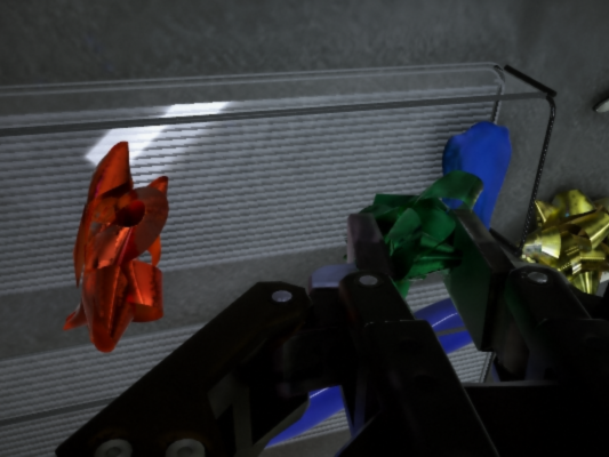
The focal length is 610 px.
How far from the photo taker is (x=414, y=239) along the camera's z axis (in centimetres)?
14.8

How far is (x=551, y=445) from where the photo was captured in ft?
0.29

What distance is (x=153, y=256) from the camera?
200 mm

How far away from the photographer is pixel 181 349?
10.3 cm

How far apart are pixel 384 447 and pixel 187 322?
19.7cm

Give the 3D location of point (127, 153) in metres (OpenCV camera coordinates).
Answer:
(-0.056, -0.024, 0.189)

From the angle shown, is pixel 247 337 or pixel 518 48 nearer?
pixel 247 337

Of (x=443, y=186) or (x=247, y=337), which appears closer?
(x=247, y=337)

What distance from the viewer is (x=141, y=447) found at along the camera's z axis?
82 millimetres

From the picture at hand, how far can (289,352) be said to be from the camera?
119mm

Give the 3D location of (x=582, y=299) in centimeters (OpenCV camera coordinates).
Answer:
(5.9, 1.5, 13.0)

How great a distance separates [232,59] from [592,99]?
0.580 ft

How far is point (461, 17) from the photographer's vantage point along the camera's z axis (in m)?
0.24

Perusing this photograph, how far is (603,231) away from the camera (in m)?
0.31

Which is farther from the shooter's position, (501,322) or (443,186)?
(443,186)

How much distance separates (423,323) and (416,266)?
0.05m

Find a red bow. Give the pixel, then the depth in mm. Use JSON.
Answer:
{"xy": [138, 221], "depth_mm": 180}

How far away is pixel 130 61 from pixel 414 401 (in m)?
0.17
